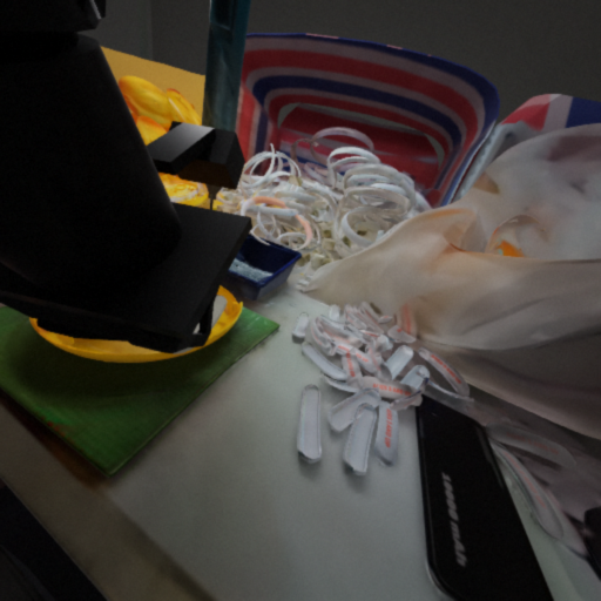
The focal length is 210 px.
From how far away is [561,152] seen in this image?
0.39 m

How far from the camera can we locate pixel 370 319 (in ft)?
1.18

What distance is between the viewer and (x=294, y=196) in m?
0.58

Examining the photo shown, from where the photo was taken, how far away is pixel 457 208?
1.223 feet

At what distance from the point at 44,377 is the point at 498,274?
45.2 centimetres

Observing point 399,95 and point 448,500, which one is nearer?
point 448,500

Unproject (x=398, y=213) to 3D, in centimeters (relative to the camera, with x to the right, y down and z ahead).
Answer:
(26.4, -23.5, 56.4)

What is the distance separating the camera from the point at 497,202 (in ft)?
1.43

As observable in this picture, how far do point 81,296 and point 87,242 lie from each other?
0.075ft

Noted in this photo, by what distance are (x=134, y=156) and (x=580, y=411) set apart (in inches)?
15.37

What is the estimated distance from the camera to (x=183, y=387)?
19.1cm

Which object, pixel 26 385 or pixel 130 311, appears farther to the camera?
pixel 26 385

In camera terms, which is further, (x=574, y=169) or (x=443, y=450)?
(x=574, y=169)

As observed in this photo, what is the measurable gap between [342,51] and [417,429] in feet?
3.04

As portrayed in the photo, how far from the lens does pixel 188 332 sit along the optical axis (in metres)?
0.07

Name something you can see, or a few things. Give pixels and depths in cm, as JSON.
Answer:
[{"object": "black power bank", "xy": [458, 512], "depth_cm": 15.8}, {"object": "label strip", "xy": [353, 447], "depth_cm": 18.6}, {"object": "blue screw bin", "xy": [284, 258], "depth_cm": 46.6}]

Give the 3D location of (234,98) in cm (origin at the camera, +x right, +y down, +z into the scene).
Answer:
(-6.7, -20.5, 21.3)

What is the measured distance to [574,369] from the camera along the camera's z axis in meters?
0.18
